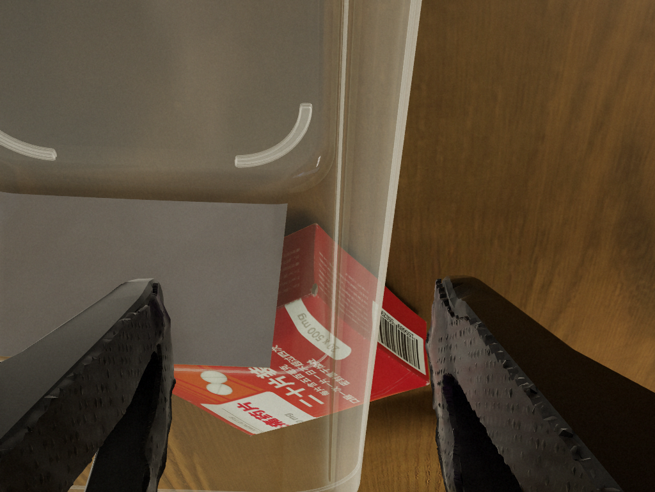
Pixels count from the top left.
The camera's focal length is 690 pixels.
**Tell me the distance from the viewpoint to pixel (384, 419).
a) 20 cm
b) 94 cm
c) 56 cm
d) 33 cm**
d) 33 cm

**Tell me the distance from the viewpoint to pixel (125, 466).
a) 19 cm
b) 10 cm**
b) 10 cm

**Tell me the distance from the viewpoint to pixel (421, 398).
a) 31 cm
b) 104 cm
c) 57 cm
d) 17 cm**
a) 31 cm

